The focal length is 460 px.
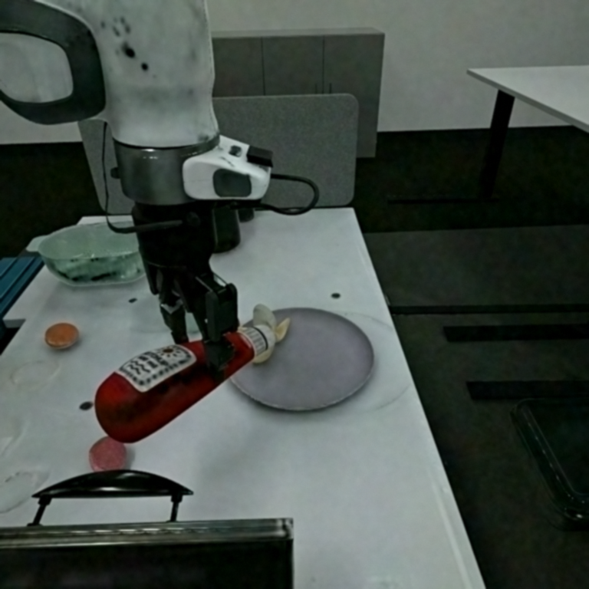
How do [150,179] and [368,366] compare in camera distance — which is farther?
[368,366]

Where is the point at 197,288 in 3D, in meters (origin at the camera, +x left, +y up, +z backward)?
(0.094, 0.006, -0.443)

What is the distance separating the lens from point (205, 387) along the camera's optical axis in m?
0.512

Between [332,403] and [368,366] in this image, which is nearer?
[332,403]

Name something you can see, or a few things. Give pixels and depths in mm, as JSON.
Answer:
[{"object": "red ketchup bottle", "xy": [138, 384], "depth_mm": 466}]

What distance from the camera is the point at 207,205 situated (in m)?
0.410

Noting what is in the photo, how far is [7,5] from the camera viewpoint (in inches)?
12.56

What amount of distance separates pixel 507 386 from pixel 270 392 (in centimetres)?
106.8

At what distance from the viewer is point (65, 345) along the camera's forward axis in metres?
0.871

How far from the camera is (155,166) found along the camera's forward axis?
0.365 metres

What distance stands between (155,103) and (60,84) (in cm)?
6.7

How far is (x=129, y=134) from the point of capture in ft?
1.171

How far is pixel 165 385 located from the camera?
476mm

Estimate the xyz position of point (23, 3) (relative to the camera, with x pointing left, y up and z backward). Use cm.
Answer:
(18.8, 20.2, -31.9)

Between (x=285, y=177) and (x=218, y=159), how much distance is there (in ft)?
0.235

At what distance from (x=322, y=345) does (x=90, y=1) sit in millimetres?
661

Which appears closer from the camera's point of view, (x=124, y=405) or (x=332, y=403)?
(x=124, y=405)

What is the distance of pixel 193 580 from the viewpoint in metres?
0.347
